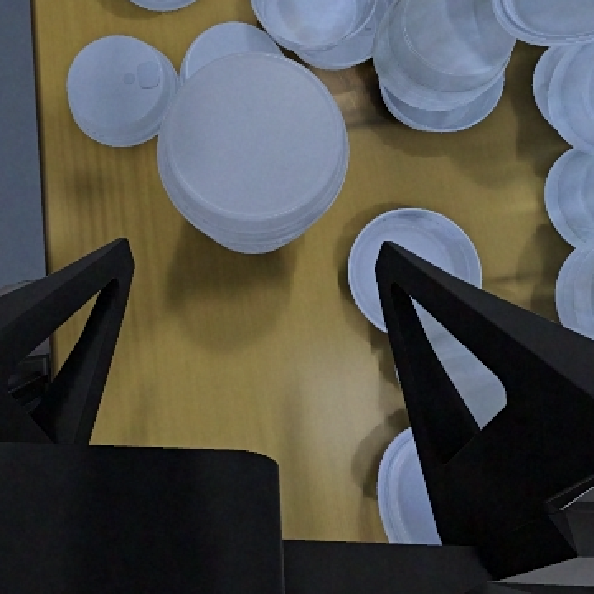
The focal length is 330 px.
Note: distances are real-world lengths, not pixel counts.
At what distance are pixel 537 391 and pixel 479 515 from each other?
0.036m

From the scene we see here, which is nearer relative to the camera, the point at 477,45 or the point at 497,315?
the point at 497,315

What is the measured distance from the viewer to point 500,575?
84mm

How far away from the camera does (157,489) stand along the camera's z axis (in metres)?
0.041

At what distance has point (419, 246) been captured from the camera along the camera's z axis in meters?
0.245

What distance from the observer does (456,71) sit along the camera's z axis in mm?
188

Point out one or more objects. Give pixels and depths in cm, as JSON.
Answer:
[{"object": "white lid", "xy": [441, 66], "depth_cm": 18.7}]

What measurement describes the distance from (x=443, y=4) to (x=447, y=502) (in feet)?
0.813

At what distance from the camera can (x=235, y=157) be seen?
11.6cm

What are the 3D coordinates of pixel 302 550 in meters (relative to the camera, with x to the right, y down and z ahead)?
(-0.002, 0.048, 0.083)

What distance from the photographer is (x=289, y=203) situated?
0.121 meters

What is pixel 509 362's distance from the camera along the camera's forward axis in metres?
0.072

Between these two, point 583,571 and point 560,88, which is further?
point 560,88

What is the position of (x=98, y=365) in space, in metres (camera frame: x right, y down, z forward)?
(-0.062, 0.017, 0.096)

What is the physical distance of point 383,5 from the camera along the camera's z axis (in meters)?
0.211

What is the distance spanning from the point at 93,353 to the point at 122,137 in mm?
181

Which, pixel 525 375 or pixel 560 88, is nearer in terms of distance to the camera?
pixel 525 375

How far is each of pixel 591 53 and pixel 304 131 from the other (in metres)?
0.209
